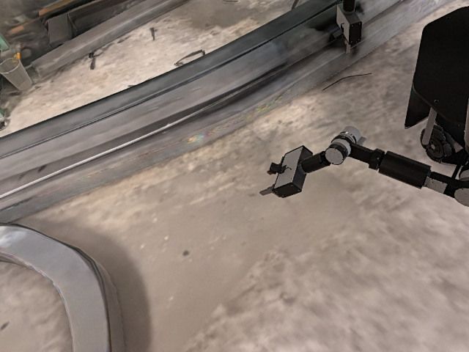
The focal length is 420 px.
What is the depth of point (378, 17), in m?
1.79
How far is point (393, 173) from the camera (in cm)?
104.7
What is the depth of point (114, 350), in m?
1.22
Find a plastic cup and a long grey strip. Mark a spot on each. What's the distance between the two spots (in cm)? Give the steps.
Plastic cup: at (9, 69), depth ~ 214.1 cm
Long grey strip: at (45, 133), depth ~ 166.1 cm
Offset in the image plane ~ 55.0 cm
Depth offset = 214.1 - 166.1 = 48.0 cm
Total distance = sqrt(offset in the image plane**2 + depth offset**2) = sqrt(55.0**2 + 48.0**2) = 73.0 cm
